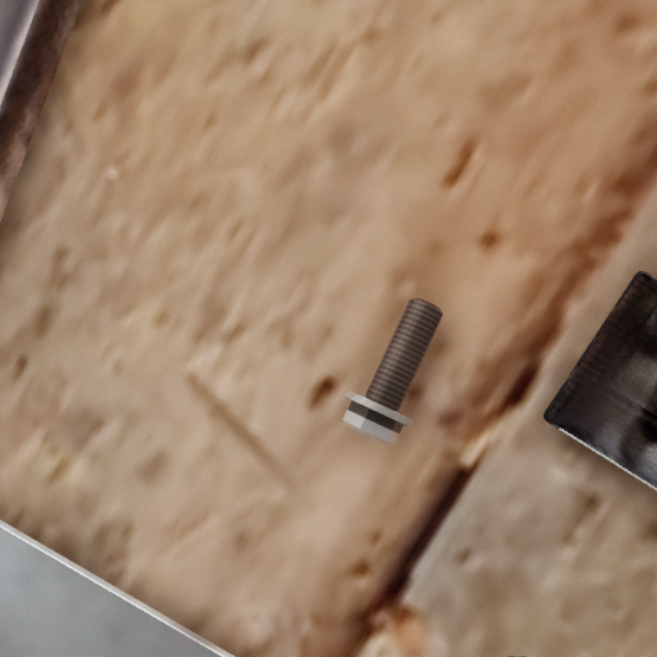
camera depth of the flanged bolt at 423,315: 14 centimetres
the spot at 416,343 camera range: 14 centimetres
the spot at 158,618 camera distance: 15 centimetres
the spot at 635,321 range from camera: 14 centimetres
the spot at 641,431 distance to camera: 14 centimetres
Euclidean distance the flanged bolt at 423,315 to the spot at 641,431: 4 centimetres
